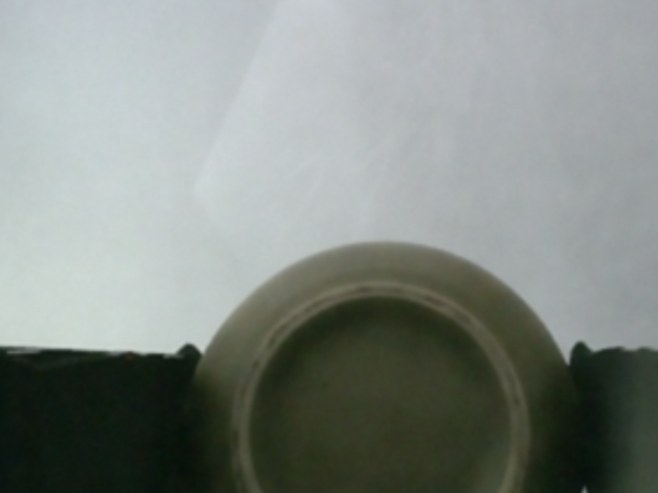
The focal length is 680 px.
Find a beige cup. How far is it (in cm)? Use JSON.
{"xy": [401, 436], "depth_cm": 9.3}
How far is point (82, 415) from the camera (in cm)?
7.2
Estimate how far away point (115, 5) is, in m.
0.769
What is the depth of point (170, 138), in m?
0.755
